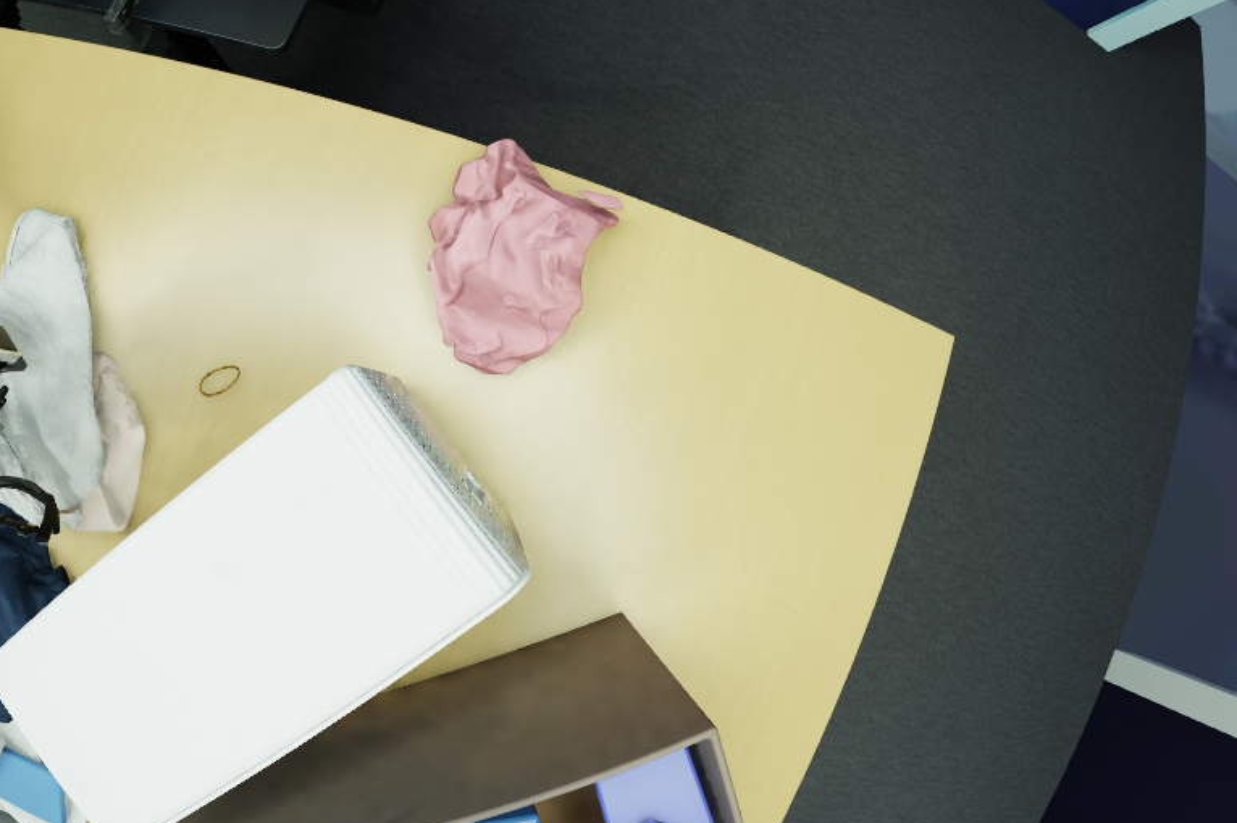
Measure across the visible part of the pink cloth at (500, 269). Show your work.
Physical span ≈ 17.1 cm
Edges: (453, 356), (548, 185)
Span in pixels = √((548 − 453)² + (356 − 185)²) = 196 px
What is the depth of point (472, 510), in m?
0.413
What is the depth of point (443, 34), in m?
1.356
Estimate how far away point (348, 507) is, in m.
0.388
